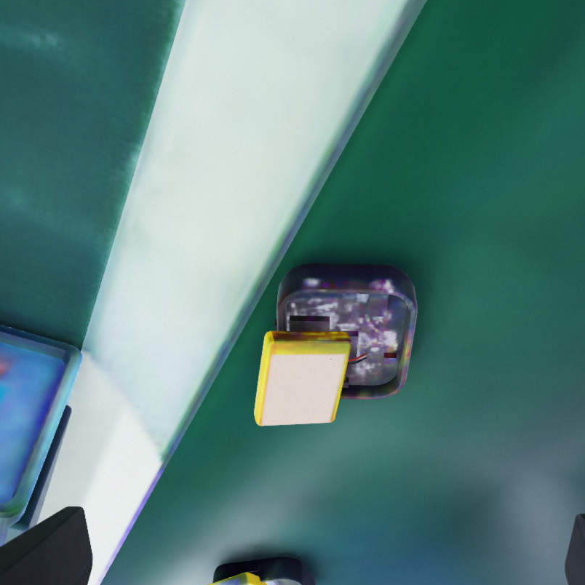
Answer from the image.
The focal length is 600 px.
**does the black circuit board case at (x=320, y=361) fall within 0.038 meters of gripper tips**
no

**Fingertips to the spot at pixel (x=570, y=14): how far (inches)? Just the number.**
4.8

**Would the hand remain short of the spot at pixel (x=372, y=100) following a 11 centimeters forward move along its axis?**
no

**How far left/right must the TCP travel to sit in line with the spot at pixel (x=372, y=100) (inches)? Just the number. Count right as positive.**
0.4

